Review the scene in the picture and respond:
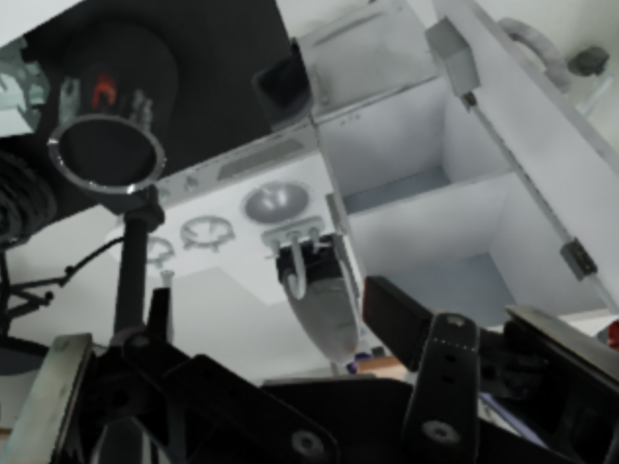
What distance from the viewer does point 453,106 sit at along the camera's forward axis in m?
0.809

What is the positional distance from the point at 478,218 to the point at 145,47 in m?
0.691

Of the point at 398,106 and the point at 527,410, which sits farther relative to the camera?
the point at 398,106

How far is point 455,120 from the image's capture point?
0.824m

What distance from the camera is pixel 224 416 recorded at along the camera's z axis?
2.89 inches

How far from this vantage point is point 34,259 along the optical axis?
1516mm

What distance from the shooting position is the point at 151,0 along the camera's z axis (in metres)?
0.166

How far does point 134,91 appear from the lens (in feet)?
0.495

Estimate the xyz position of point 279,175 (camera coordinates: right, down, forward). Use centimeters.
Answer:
(-8.8, -11.7, 76.2)

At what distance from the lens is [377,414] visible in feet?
0.294

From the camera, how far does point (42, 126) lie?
199mm

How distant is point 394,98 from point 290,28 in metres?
0.406

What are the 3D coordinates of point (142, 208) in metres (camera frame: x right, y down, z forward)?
(-0.145, -0.020, 0.275)

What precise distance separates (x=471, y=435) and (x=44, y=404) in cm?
8.6

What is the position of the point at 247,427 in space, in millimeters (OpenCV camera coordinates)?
(-14, 38, 71)

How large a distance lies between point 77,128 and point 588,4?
1.410 meters

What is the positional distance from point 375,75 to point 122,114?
29.12 inches

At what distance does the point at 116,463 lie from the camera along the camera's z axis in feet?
0.583

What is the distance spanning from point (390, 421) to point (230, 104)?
0.654ft
